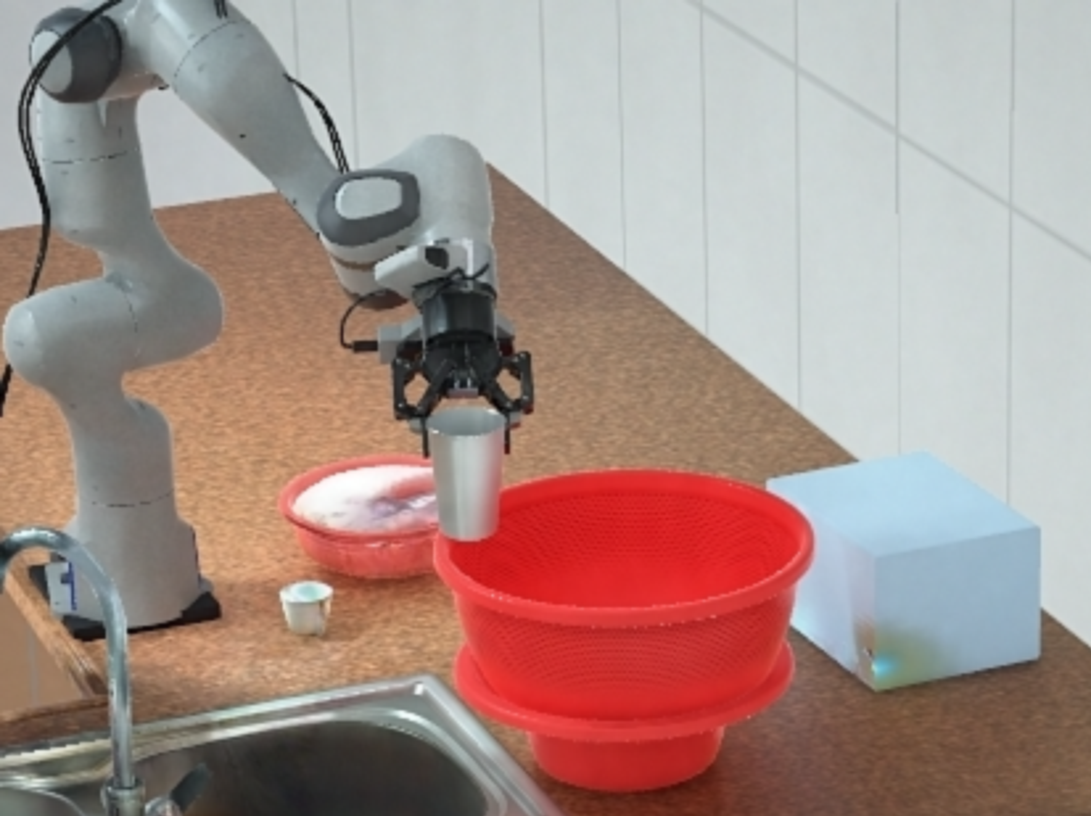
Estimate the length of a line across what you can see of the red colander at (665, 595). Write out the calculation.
Actual span ≈ 34.6 cm
Edges: (454, 595), (795, 595)
Apparent span = 795 - 454 = 341 px
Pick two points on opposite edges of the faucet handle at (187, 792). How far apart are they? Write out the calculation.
Actual span ≈ 7.0 cm
Edges: (162, 815), (212, 771)
Apparent span = sqrt((212 - 162)^2 + (815 - 771)^2) = 67 px
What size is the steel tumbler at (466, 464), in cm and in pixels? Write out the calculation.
Actual span ≈ 13.7 cm
Edges: (466, 406), (466, 541)
Apparent span = 541 - 406 = 135 px
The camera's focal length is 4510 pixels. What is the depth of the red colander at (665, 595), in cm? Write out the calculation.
Depth = focal length * actual span / apparent span = 4510 * 34.6 / 341 = 457.6 cm
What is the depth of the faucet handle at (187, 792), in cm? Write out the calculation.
Depth = focal length * actual span / apparent span = 4510 * 7.0 / 67 = 471.2 cm
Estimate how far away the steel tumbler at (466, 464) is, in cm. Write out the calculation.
Depth = focal length * actual span / apparent span = 4510 * 13.7 / 135 = 457.7 cm
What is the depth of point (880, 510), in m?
4.906
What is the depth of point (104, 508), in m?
4.989
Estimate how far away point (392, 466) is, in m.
5.322
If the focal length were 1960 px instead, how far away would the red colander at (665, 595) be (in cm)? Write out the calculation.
Depth = focal length * actual span / apparent span = 1960 * 34.6 / 341 = 198.9 cm
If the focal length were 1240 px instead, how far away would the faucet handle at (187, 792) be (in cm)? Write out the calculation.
Depth = focal length * actual span / apparent span = 1240 * 7.0 / 67 = 129.6 cm
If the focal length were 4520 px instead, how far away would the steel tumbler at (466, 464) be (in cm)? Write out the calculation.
Depth = focal length * actual span / apparent span = 4520 * 13.7 / 135 = 458.7 cm
